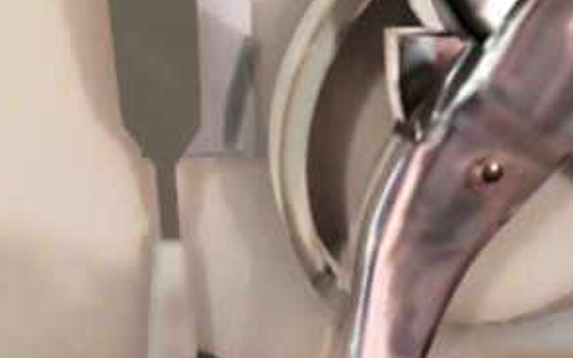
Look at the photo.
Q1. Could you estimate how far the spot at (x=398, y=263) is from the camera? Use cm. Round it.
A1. 9 cm

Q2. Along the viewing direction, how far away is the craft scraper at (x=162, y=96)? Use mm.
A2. 93 mm

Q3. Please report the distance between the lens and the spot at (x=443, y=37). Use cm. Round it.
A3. 9 cm

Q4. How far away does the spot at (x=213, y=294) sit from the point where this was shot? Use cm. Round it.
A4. 12 cm

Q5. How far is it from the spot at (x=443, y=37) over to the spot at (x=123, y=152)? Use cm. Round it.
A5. 6 cm

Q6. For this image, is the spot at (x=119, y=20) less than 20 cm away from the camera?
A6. yes

